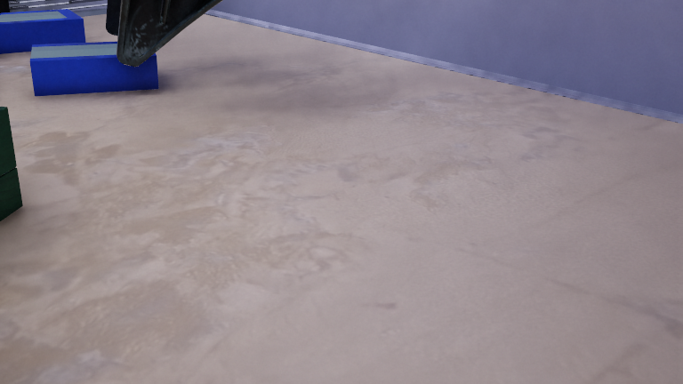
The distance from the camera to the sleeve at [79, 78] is 444 millimeters.
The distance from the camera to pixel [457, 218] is 302 millimeters.
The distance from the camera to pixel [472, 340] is 223 millimeters.
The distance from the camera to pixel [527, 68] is 566 millimeters.
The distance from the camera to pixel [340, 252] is 271 millimeters.
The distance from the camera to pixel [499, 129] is 412 millimeters.
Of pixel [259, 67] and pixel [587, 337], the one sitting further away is pixel [259, 67].
